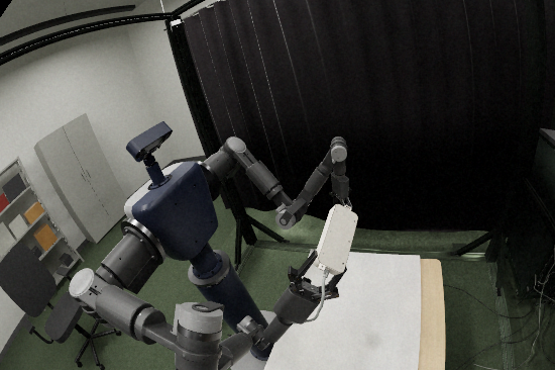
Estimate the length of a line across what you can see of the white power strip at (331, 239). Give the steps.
Actual span ~ 7.4 cm
Edges: (320, 237), (351, 245)
Apparent span = sqrt((351 - 320)**2 + (245 - 237)**2) = 32 px
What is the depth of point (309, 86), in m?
1.545
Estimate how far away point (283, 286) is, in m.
1.766
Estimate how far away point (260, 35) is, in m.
1.458
